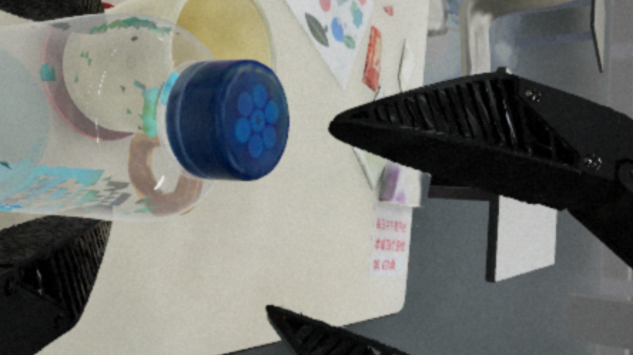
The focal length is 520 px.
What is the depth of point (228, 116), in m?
0.119
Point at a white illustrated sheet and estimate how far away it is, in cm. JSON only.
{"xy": [337, 29], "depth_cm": 60.7}
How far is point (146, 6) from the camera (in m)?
0.272
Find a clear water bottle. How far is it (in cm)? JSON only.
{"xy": [54, 151], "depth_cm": 12.8}
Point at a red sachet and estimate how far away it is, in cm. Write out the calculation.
Pixel: (371, 70)
Edge pixels: (369, 88), (376, 27)
Span in the image = √((376 − 369)² + (88 − 27)²) = 61 px
Physical span ≈ 8.3 cm
Distance from the camera = focal length × physical span ÷ span in the image = 520 × 8.3 ÷ 61 = 70.8 cm
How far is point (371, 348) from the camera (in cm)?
12.3
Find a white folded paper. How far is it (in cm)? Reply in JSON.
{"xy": [409, 56], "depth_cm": 78.2}
